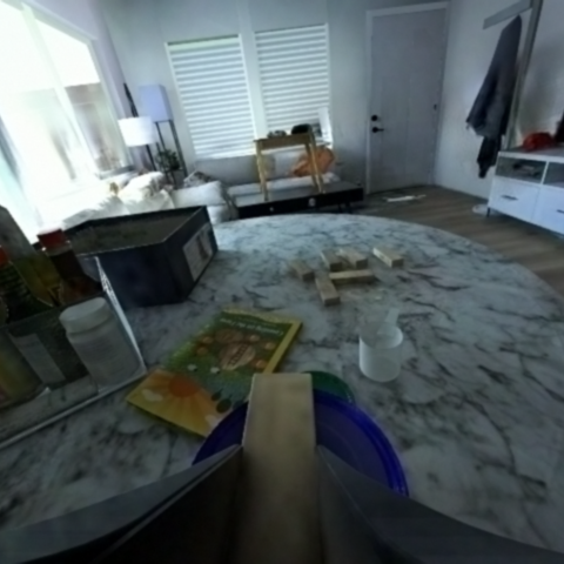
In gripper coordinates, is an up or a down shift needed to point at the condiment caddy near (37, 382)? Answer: Down.
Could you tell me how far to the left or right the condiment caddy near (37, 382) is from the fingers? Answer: 257 millimetres left.
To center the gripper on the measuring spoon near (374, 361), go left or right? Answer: Right.
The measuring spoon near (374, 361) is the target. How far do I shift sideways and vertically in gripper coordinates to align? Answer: 89 millimetres right, 92 millimetres down.
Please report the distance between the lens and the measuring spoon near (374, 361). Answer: 294 millimetres.
